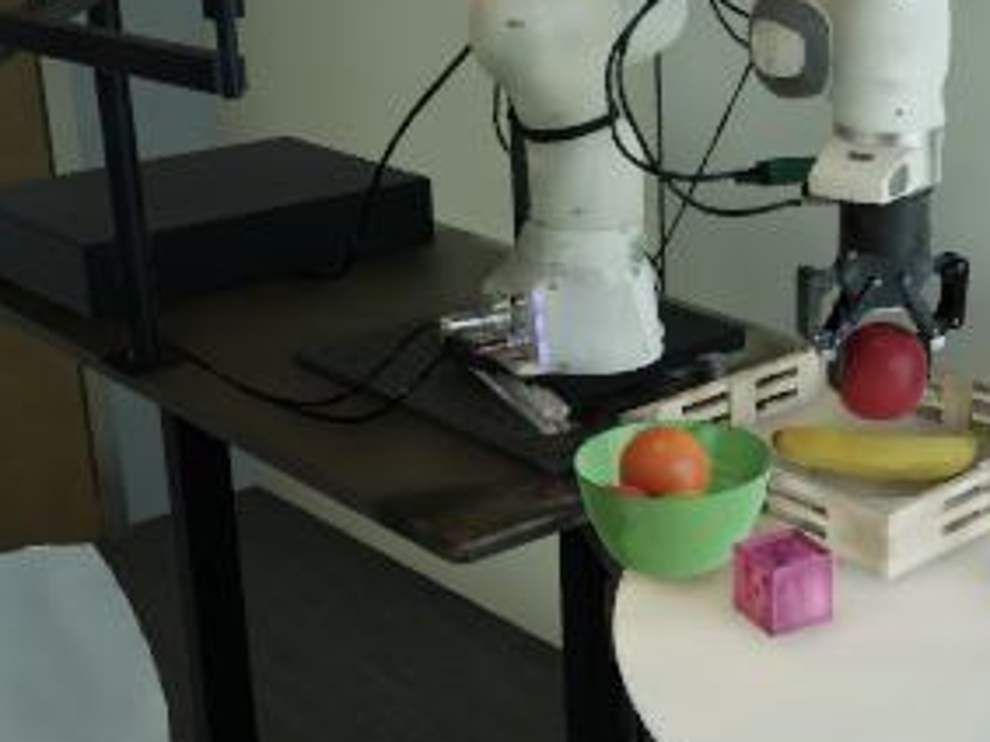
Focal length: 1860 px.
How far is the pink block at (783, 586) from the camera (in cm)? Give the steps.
Actual size ~ 8.0 cm
Endpoints: (783, 528), (783, 632)
Size in the image = 632 - 528 = 104 px
Depth = focal length * actual size / size in the image = 1860 * 8.0 / 104 = 143.1 cm
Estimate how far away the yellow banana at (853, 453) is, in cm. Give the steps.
Actual size ~ 16.6 cm
Endpoints: (780, 453), (976, 453)
Size in the image = 976 - 780 = 196 px
Depth = focal length * actual size / size in the image = 1860 * 16.6 / 196 = 157.5 cm
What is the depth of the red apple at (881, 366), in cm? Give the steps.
Actual size ~ 8.0 cm
Endpoints: (881, 322), (881, 420)
Size in the image = 420 - 322 = 98 px
Depth = focal length * actual size / size in the image = 1860 * 8.0 / 98 = 151.8 cm
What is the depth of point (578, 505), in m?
1.648
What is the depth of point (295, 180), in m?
2.404
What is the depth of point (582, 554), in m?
1.887
